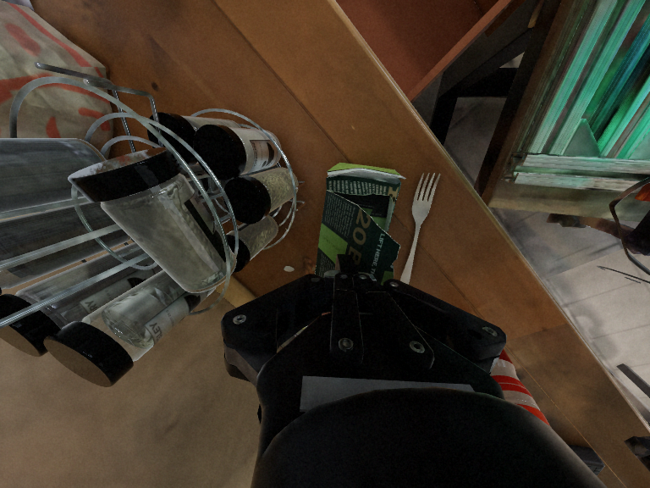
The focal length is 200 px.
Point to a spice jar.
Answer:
[188, 235]

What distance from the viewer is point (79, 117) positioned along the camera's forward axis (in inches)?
10.20

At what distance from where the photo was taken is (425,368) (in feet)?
0.218

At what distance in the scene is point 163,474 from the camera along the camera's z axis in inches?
8.46

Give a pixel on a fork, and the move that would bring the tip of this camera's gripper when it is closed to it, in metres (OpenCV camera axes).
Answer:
(417, 211), offset (0.103, -0.060, 0.083)

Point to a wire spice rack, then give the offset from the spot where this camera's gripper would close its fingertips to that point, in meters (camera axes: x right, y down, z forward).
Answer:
(20, 94), offset (-0.192, -0.105, -0.056)

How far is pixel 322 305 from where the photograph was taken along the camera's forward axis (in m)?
0.123

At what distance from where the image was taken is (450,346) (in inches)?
3.61

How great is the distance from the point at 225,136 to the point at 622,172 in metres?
0.451

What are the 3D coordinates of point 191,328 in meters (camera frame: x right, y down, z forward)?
(-0.202, 0.128, 0.301)

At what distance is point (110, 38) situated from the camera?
0.838 ft

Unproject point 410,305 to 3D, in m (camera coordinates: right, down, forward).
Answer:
(0.051, 0.037, 0.119)

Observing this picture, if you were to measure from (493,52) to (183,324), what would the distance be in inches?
29.92

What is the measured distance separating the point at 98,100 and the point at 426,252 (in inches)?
19.82

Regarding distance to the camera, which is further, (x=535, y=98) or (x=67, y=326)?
(x=535, y=98)

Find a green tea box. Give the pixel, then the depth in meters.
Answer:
(340, 221), 0.177 meters

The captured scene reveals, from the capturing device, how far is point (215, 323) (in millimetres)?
327

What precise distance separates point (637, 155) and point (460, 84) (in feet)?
1.691

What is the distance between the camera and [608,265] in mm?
994
